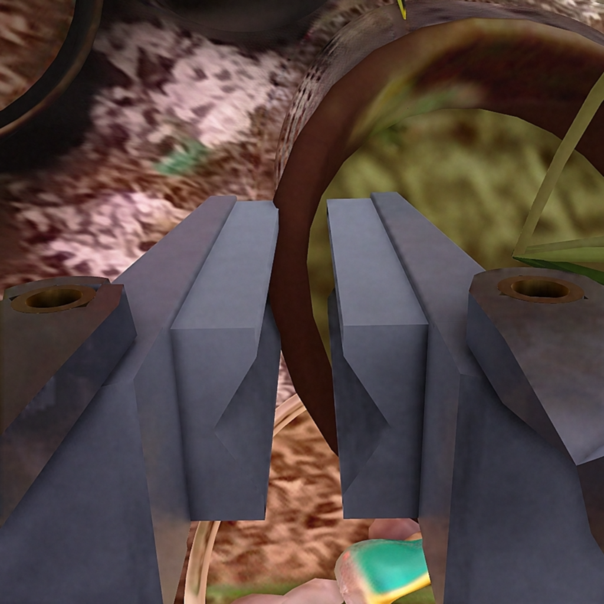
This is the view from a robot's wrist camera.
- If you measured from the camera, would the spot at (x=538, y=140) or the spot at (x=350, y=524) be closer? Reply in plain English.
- Between the spot at (x=538, y=140) and the spot at (x=350, y=524), the one closer to the camera is the spot at (x=538, y=140).
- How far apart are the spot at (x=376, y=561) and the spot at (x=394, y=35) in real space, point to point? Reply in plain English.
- Going straight from the spot at (x=376, y=561) to the spot at (x=394, y=35) covers 13.9 inches.
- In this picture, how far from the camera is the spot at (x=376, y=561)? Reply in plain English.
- The camera depth at the spot at (x=376, y=561) is 9.5 inches.
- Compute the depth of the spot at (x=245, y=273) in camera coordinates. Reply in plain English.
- The depth of the spot at (x=245, y=273) is 2.7 inches.
